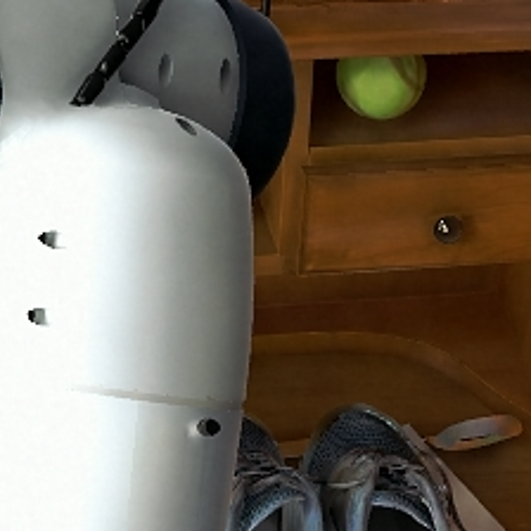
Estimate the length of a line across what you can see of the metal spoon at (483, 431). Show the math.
Physical size ≈ 7.5 cm
Edges: (427, 442), (521, 424)
Size in pixels = √((521 − 427)² + (442 − 424)²) = 96 px
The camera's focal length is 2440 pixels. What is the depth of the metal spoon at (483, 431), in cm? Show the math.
Depth = focal length × physical size ÷ size in pixels = 2440 × 7.5 ÷ 96 = 190.6 cm
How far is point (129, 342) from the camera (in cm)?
91.5
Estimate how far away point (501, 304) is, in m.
1.970
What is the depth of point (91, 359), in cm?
91.4
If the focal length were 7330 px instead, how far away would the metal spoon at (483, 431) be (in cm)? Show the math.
Depth = focal length × physical size ÷ size in pixels = 7330 × 7.5 ÷ 96 = 572.7 cm
